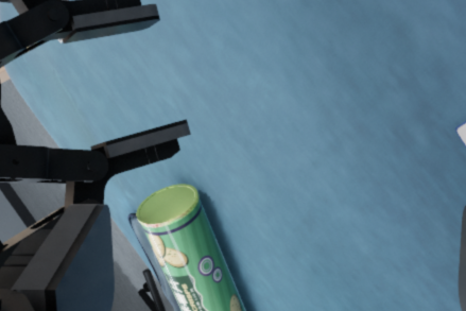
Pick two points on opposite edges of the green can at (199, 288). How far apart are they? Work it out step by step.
Actual size: about 6.4 cm
Opposite edges: (176, 299), (231, 274)
Apparent size = sqrt((231 - 176)^2 + (299 - 274)^2) = 60 px
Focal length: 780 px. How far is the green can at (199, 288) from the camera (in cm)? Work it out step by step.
Depth = focal length * actual size / apparent size = 780 * 6.4 / 60 = 83.2 cm
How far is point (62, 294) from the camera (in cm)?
11.7
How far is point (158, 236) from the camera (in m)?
0.780
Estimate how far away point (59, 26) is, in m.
0.304
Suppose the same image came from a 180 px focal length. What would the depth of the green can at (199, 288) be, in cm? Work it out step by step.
Depth = focal length * actual size / apparent size = 180 * 6.4 / 60 = 19.2 cm
